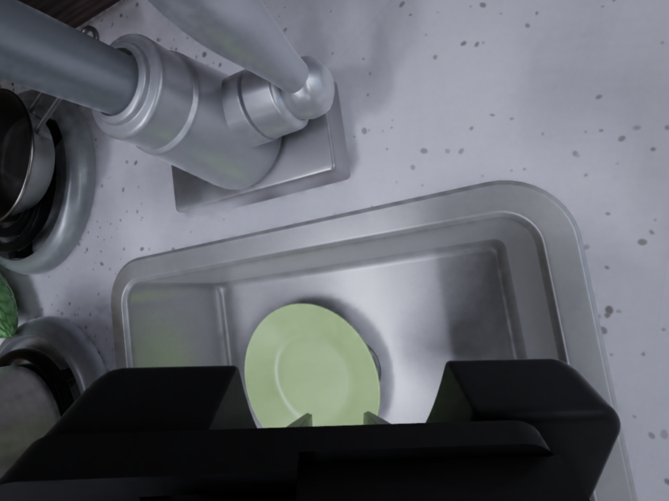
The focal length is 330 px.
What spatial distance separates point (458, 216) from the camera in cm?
12.7

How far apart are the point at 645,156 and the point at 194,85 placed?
0.151 m

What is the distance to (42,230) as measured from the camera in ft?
0.771

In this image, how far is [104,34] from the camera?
219 millimetres

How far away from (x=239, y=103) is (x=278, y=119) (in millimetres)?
14

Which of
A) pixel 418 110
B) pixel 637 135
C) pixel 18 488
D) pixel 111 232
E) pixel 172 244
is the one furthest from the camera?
pixel 111 232

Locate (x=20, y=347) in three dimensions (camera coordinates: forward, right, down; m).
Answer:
(0.244, -0.215, 0.066)

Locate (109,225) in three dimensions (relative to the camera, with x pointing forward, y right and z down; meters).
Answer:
(0.216, -0.140, -0.016)

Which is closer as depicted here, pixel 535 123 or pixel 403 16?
pixel 535 123

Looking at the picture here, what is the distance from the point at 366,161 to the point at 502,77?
62 mm

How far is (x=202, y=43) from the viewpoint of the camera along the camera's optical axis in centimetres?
8.0

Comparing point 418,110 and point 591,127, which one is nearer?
point 591,127

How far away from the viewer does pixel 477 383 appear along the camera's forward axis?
0.150 feet

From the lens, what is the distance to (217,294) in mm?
261

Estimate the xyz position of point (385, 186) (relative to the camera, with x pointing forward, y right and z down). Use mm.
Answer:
(142, 23, -28)

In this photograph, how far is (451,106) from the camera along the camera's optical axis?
13.1cm

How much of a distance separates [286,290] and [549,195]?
17.2cm

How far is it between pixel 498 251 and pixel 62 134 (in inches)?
10.82

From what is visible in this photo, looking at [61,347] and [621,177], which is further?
[61,347]

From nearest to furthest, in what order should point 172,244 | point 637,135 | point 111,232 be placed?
1. point 637,135
2. point 172,244
3. point 111,232

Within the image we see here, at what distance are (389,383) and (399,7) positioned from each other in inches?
7.87

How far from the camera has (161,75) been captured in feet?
0.322

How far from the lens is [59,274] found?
0.236 meters
